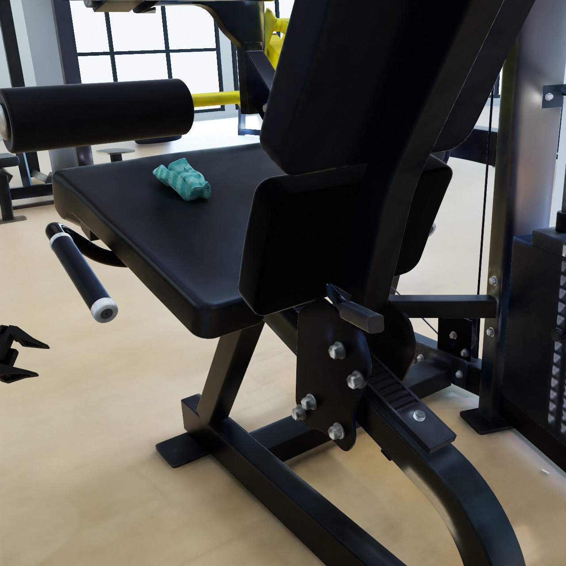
How far is it from the black side handle @ (71, 258) over to the black adjustment lever @ (353, 313)? Reply in plain English.
Best guess: 17.5 in.

Checking: how far is the black side handle @ (71, 258) from my camera right now? Reply in plain English.
34.8 in.

Depth estimate for the black adjustment lever @ (353, 313), please. Reply in plain English.
About 25.6 in from the camera.

Estimate the camera's range to pixel (540, 189). Reply in plain English.
About 51.5 in from the camera.

Please tell me the depth of pixel (296, 432) as seen from the camera. Reply in plain English.
Roughly 53.5 in from the viewpoint.

How far does the camera sit from pixel (449, 26)? Reply in plain English.
Its depth is about 24.1 in.

